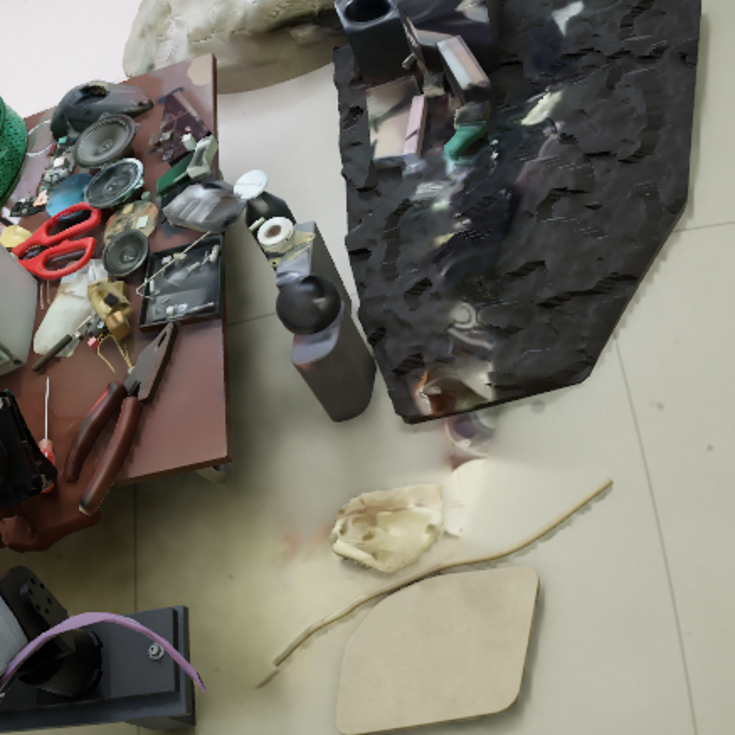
depth to the beige slab @ (444, 624) ... 868 millimeters
Euclidean distance the surface at (606, 276) to the beige slab @ (444, 624) ... 443 millimeters
the surface at (187, 441) depth value ... 842 millimeters
the surface at (165, 416) depth ... 863 millimeters
nearer to lens (the surface at (606, 276) / the surface at (172, 616)) ... the surface at (172, 616)
the surface at (581, 332) z distance from camera ... 992 millimeters
